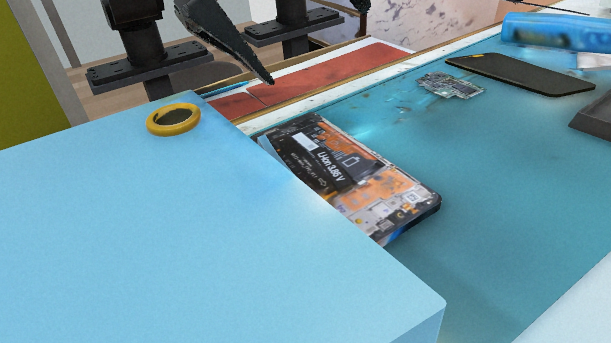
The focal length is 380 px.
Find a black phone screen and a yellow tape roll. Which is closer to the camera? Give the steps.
Black phone screen: at (484, 67), depth ≈ 43.9 cm
Yellow tape roll: at (181, 114), depth ≈ 24.2 cm
Comparison: 24.2 < 43.9
Closer to the camera: yellow tape roll
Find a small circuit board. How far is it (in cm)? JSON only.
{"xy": [463, 89], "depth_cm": 40.2}
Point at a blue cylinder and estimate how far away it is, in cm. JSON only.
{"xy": [587, 36], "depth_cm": 44.3}
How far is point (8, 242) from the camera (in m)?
0.162
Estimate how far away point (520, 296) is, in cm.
21.0
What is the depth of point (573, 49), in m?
0.461
